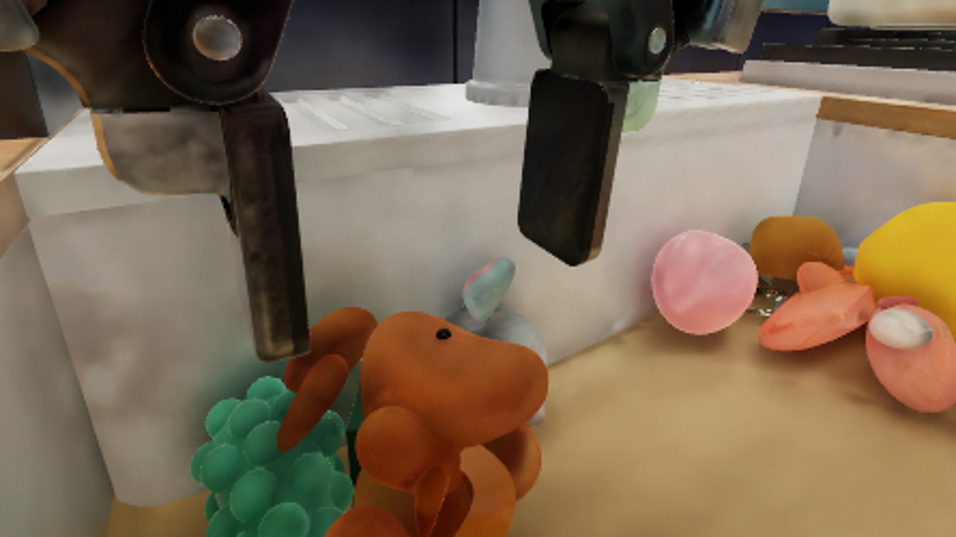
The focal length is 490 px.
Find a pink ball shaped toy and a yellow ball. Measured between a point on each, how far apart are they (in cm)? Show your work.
Pink ball shaped toy: pixel (699, 297), depth ~ 19.3 cm
Yellow ball: pixel (944, 252), depth ~ 17.1 cm
Difference in the image plane ~ 7.9 cm
Depth difference = 19.3 - 17.1 = 2.2 cm
Total distance = sqrt(difference in the image plane**2 + depth difference**2) = sqrt(7.9**2 + 2.2**2) = 8.2 cm
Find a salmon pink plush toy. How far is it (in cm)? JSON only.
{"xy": [905, 334], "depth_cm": 15.8}
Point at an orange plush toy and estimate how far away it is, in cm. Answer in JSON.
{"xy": [437, 460], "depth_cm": 9.4}
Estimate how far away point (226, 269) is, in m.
0.129
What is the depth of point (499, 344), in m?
0.104
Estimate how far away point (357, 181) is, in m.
0.140
